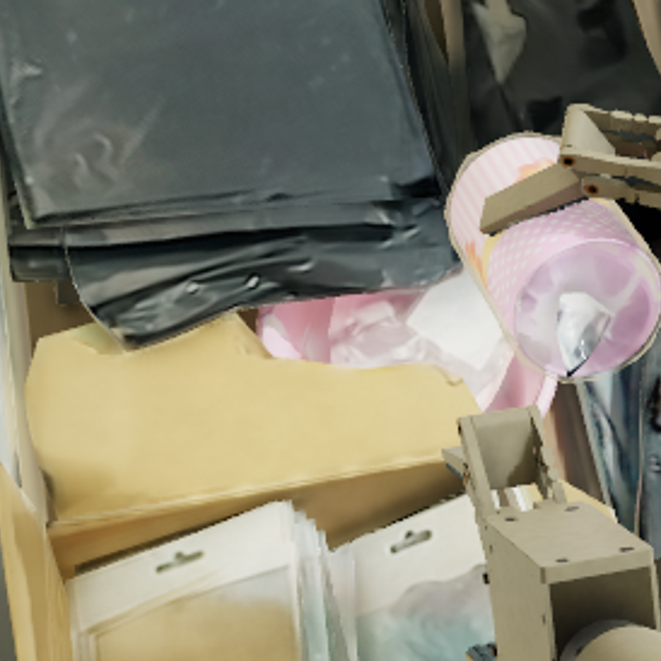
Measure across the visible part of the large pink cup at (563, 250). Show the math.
Physical size ≈ 7.3 cm
Edges: (485, 300), (624, 213)
Apparent size = √((624 - 485)² + (300 - 213)²) = 164 px
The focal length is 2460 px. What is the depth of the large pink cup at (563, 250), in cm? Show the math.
Distance = focal length · physical size / apparent size = 2460 · 7.3 / 164 = 109.5 cm
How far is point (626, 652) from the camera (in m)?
0.788
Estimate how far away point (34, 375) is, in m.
1.402
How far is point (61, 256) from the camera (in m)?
1.419
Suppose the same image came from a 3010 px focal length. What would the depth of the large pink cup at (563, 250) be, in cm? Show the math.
Distance = focal length · physical size / apparent size = 3010 · 7.3 / 164 = 134.0 cm
